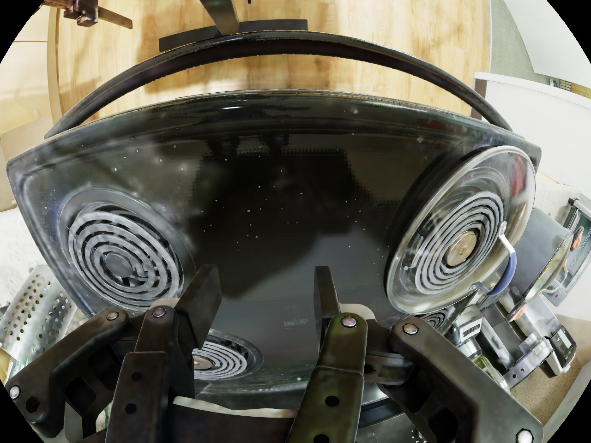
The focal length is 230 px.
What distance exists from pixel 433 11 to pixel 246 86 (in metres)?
1.130

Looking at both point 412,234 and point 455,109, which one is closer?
point 412,234

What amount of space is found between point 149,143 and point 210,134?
2.06 inches

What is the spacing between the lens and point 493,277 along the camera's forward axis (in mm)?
484

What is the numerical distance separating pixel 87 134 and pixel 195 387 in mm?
551

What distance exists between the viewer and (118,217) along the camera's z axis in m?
0.168

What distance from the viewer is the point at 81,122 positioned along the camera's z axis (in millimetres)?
177

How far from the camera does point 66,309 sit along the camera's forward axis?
0.235m

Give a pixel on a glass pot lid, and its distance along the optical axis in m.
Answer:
[539,284], 0.288 m

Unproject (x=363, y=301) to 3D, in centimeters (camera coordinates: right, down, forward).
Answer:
(9.8, 11.5, 30.8)

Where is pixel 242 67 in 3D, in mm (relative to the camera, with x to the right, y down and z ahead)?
(-231, -673, 836)

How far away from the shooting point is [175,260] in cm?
23.6

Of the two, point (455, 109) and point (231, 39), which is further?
point (455, 109)

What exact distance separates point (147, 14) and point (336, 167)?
3.932ft

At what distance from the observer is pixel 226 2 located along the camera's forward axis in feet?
1.233

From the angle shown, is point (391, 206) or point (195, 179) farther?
point (391, 206)

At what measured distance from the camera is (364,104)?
0.157 metres

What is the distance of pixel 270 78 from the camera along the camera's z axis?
2.903 feet
